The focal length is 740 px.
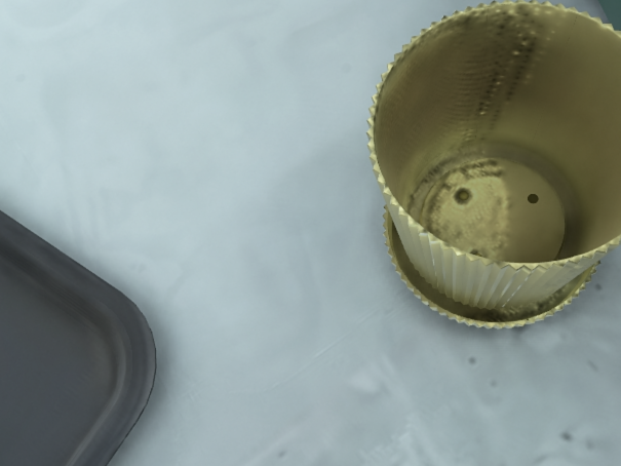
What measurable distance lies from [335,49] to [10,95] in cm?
17.2

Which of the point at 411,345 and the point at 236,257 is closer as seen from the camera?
the point at 411,345

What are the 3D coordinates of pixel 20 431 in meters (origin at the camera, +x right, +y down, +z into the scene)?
(-0.126, 0.086, 0.322)

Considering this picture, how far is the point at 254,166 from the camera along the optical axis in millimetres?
355

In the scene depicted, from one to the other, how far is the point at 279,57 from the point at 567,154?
5.86 inches

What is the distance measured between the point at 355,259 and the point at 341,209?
0.98 inches

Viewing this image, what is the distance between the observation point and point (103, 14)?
39.8 centimetres

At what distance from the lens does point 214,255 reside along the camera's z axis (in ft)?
1.123

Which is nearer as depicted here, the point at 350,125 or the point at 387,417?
the point at 387,417

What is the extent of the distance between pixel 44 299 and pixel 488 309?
0.199 meters

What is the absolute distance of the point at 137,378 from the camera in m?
0.305

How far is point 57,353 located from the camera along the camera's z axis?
0.332 meters

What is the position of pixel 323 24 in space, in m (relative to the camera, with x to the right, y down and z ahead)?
(0.007, -0.106, 0.377)

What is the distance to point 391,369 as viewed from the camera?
1.030ft

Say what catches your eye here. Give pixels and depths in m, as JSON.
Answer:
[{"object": "gold flower pot", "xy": [480, 110], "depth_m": 0.309}]

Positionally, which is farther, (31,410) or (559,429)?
(31,410)

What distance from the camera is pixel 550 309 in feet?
0.977

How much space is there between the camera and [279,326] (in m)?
0.327
